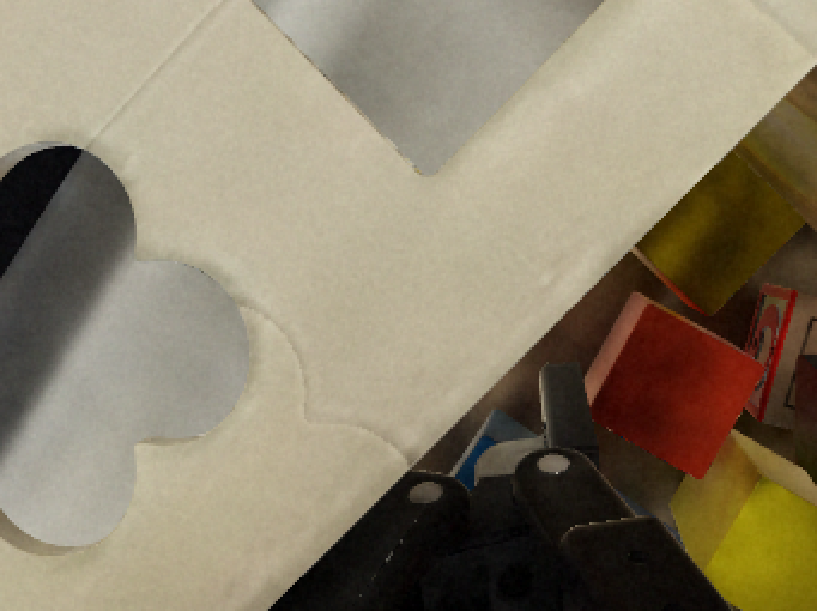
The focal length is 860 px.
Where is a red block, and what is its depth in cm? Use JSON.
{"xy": [698, 386], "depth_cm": 16.7}
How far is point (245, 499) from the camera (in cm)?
9.2
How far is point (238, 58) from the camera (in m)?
0.092
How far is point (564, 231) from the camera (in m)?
0.088
